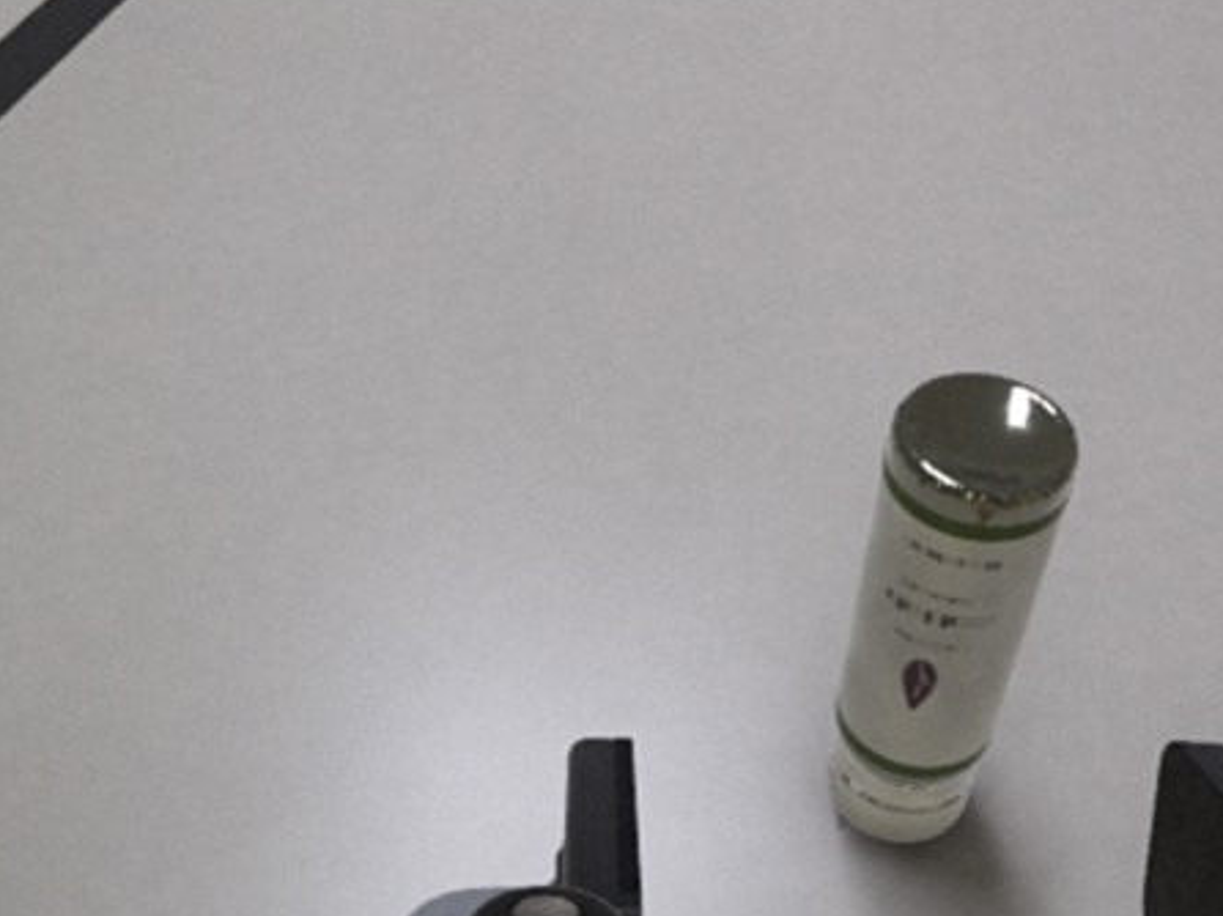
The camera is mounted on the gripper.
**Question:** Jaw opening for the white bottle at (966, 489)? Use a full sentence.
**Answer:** In reality, the white bottle at (966, 489) is 0.9 inches wide.

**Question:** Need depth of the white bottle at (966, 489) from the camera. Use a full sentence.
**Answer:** Relative to the camera, the white bottle at (966, 489) sits at a depth of 7.6 inches.

